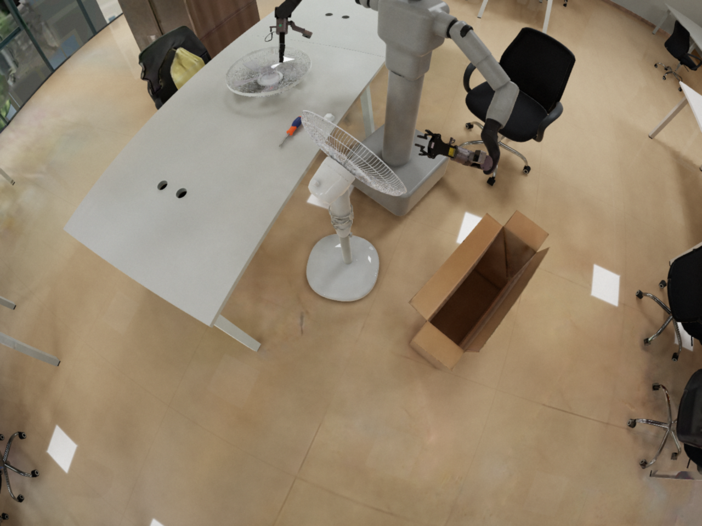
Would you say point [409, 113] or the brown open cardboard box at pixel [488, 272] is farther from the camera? The brown open cardboard box at pixel [488, 272].
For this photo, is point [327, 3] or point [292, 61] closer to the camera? Point [292, 61].
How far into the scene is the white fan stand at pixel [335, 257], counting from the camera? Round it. Roughly 2.0 m.
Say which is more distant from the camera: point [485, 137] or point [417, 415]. Point [417, 415].
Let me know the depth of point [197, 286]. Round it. Roughly 1.1 m.
